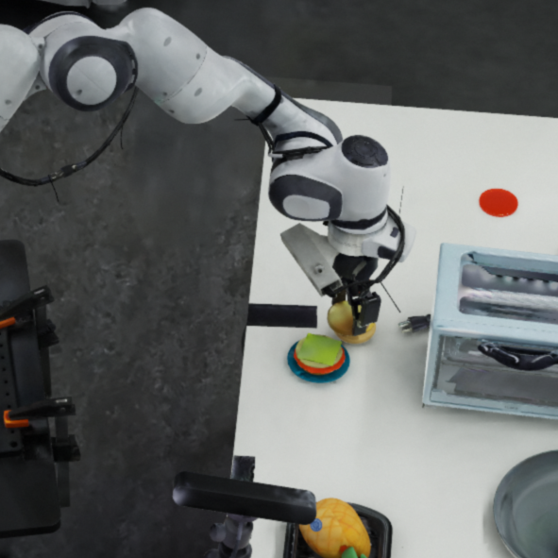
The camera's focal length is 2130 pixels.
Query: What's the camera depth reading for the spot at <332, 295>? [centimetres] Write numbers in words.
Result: Three hundred fourteen centimetres
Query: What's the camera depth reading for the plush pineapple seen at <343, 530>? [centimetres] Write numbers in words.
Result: Three hundred three centimetres
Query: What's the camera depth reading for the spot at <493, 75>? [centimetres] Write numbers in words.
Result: Five hundred nine centimetres
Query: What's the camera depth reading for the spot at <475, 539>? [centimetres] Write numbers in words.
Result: Three hundred twelve centimetres
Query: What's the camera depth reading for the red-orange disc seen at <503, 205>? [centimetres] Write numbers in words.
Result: Three hundred sixty-two centimetres
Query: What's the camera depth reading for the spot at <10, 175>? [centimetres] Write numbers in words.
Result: Three hundred sixteen centimetres
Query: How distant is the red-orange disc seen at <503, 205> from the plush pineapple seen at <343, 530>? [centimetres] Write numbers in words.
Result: Eighty-two centimetres
